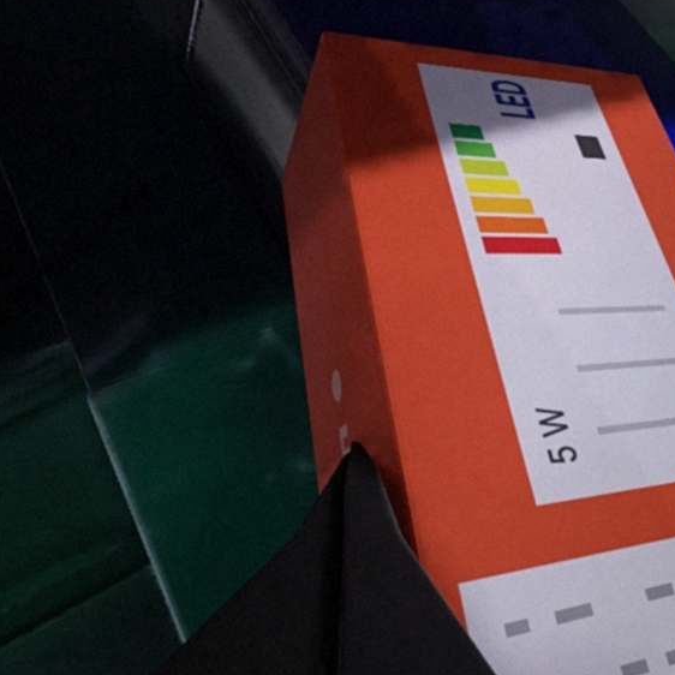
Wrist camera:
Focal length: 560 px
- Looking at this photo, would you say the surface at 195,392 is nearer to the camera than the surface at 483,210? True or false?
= False
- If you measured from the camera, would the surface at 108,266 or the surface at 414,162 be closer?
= surface at 414,162
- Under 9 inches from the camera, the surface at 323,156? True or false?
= True
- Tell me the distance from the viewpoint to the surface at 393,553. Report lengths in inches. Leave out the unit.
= 2.9
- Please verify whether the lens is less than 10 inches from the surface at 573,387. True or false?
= True
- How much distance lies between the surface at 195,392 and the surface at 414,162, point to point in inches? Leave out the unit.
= 7.2
